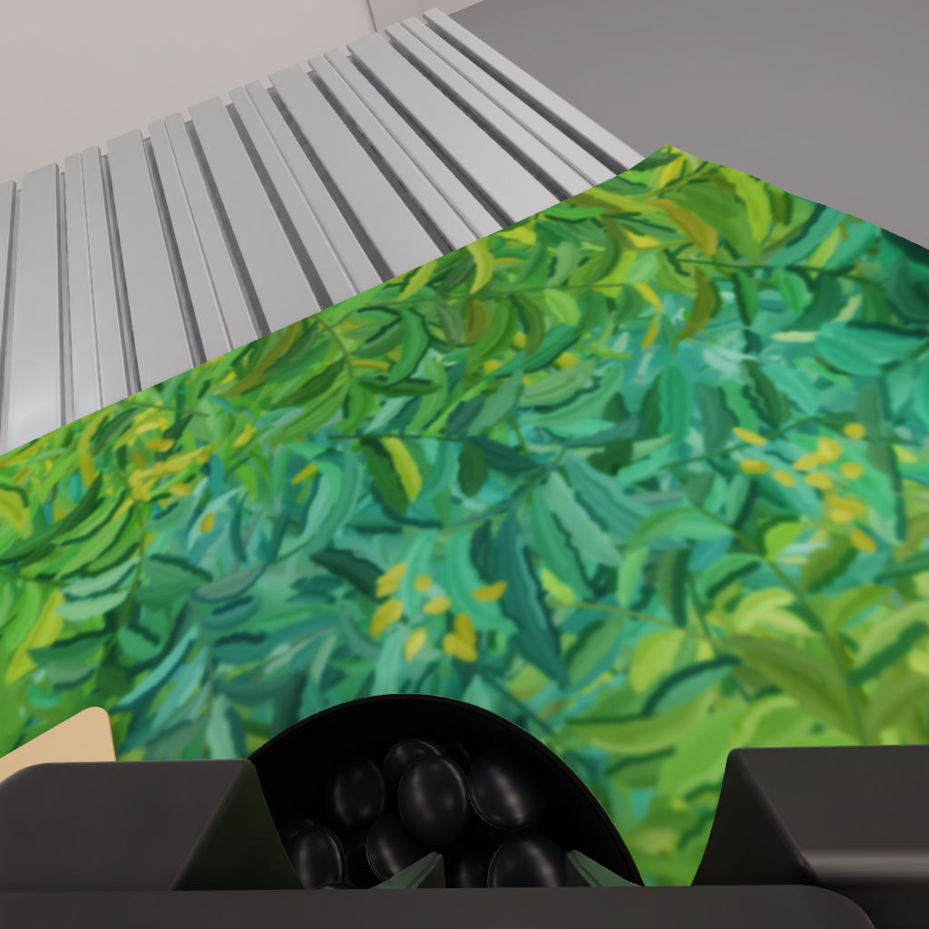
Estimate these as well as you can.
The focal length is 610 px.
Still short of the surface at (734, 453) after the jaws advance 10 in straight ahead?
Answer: No.
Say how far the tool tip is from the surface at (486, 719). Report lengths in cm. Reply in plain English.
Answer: Straight-line range from the fingertips to the surface at (486, 719): 3.6 cm.
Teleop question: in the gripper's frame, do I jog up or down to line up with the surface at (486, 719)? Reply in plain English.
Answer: In the gripper frame, pointing straight at the surface at (486, 719) requires the gripper to move up.
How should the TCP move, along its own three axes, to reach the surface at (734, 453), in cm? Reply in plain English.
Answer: The TCP reaches the surface at (734, 453) after a tool-frame translation of 9.7 cm right, 5.8 cm up and 14.0 cm forward.
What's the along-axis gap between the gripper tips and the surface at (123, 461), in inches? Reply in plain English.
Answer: For the fingertips to be even with the surface at (123, 461), the arm must advance 7.6 in.
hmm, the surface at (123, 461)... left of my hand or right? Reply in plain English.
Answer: In this image, the surface at (123, 461) sits on the gripper's left.
